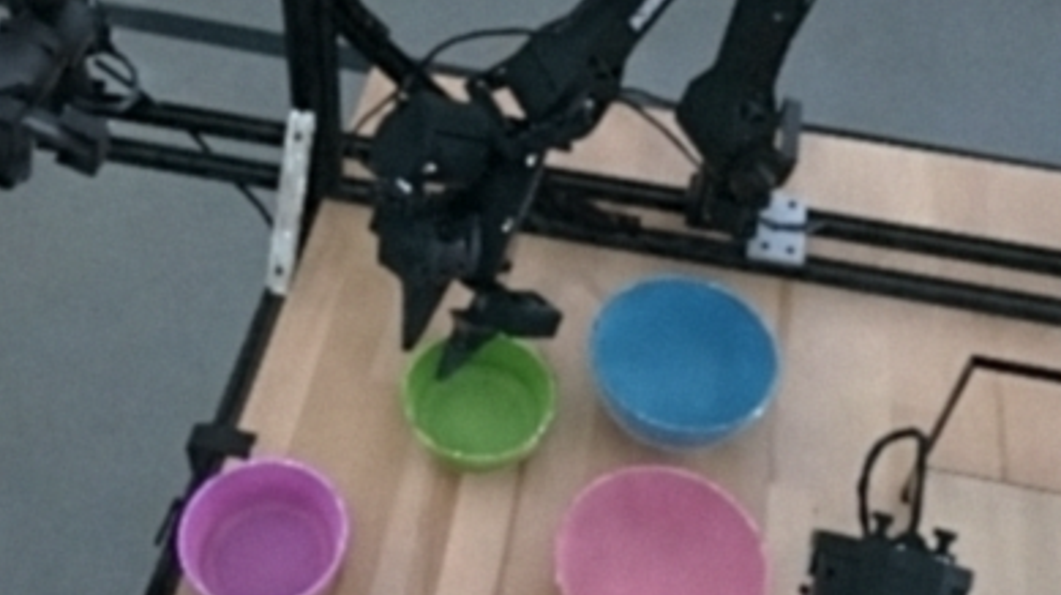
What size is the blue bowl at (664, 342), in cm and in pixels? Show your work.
Actual size: about 14.9 cm
Opposite edges: (614, 295), (744, 425)
Size in pixels = sqrt((744 - 614)^2 + (425 - 295)^2) = 184 px
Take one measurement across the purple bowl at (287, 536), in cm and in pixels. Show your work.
Actual size: about 11.7 cm
Opposite edges: (180, 541), (343, 541)
Size in pixels = 343 - 180 = 163 px
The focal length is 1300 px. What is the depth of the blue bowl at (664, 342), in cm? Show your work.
Depth = focal length * actual size / size in pixels = 1300 * 14.9 / 184 = 105.3 cm
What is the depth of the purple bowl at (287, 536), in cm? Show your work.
Depth = focal length * actual size / size in pixels = 1300 * 11.7 / 163 = 93.3 cm
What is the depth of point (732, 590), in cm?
93.2
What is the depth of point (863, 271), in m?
1.15
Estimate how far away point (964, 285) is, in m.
1.13
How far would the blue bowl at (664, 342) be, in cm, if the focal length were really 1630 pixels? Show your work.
Depth = focal length * actual size / size in pixels = 1630 * 14.9 / 184 = 132.0 cm
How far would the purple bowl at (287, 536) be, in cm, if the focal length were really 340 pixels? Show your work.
Depth = focal length * actual size / size in pixels = 340 * 11.7 / 163 = 24.4 cm
